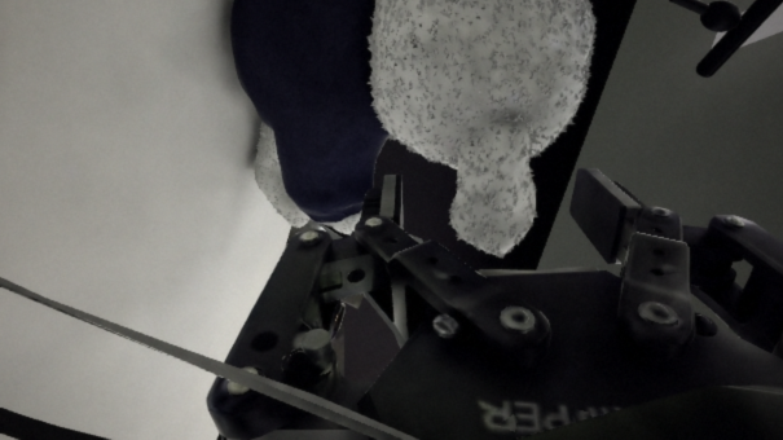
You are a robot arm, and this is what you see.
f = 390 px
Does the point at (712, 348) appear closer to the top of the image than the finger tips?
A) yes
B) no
B
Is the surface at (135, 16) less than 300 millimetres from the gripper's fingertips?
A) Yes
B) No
A
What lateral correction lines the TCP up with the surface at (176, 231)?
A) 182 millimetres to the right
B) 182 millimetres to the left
B
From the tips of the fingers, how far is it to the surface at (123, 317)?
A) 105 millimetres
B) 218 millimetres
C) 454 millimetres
B
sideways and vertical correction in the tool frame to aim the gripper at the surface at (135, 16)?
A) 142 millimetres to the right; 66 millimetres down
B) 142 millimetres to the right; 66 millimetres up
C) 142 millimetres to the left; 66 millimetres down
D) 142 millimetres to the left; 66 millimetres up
D
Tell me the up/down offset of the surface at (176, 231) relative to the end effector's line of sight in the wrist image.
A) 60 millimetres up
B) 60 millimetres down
B
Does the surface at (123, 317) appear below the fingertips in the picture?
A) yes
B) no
A
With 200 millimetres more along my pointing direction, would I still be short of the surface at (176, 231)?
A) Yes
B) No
B
